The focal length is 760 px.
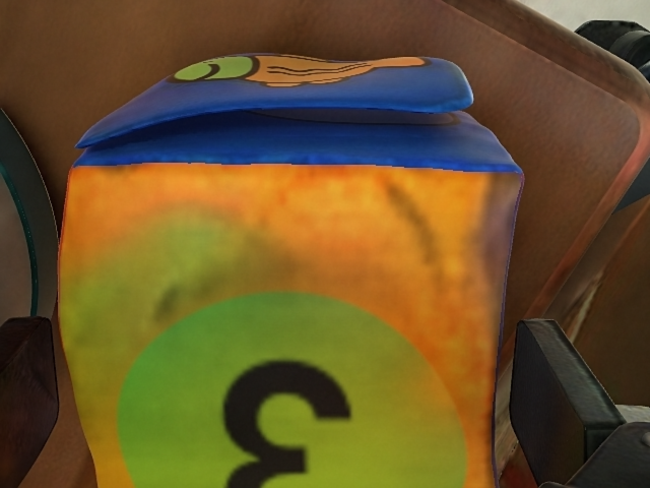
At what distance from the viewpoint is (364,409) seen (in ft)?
0.42

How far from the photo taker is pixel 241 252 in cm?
12.1

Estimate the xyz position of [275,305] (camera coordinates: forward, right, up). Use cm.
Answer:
(12.3, -0.8, -1.0)

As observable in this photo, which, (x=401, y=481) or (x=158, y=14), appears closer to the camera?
(x=401, y=481)

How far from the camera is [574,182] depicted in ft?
0.65

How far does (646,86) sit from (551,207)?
3.9cm

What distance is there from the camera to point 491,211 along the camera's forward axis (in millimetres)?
121

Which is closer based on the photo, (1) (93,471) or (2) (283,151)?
(2) (283,151)

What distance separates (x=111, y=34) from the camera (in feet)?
0.61

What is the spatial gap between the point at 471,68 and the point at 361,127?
6.6 cm

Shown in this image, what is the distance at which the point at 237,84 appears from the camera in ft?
0.46

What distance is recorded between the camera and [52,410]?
14.0 centimetres

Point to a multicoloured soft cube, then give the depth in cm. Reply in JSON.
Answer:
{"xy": [343, 324], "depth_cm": 12.4}

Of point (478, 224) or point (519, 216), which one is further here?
point (519, 216)

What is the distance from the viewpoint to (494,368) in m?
0.13

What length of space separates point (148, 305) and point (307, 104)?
42 mm

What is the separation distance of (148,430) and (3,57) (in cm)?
11.0

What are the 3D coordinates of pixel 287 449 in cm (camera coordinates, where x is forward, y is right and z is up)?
(13.0, -0.6, -3.5)
